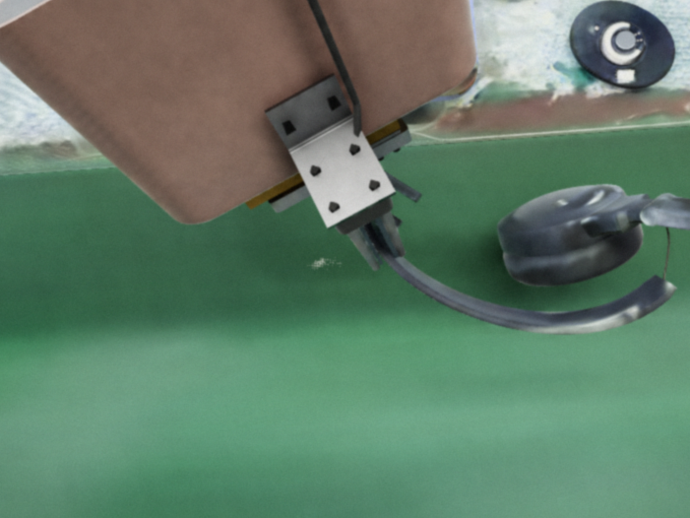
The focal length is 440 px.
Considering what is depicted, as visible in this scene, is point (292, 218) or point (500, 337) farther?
point (292, 218)

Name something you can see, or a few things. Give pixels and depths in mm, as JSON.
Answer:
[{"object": "black headphones", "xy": [584, 225], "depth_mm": 273}, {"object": "black speaker plate", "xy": [613, 33], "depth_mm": 394}]

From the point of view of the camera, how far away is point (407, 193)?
0.263m

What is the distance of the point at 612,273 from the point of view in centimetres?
38.1

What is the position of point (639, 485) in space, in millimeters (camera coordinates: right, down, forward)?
(258, 198, 359)

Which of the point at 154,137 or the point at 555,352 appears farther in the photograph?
the point at 555,352

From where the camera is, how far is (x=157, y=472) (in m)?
0.409

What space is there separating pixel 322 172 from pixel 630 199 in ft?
0.688

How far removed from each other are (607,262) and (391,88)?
0.201m

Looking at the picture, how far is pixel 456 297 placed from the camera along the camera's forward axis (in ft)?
0.842

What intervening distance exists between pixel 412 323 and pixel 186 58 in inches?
11.95

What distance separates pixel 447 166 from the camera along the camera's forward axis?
0.410m

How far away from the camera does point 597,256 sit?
0.905 feet

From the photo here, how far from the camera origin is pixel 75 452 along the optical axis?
42.0cm

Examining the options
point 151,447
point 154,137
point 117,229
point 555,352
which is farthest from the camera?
point 117,229

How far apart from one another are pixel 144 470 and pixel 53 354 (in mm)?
137

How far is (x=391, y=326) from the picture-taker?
39.9 cm

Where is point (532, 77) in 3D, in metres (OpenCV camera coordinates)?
(0.177, -0.170, 0.409)
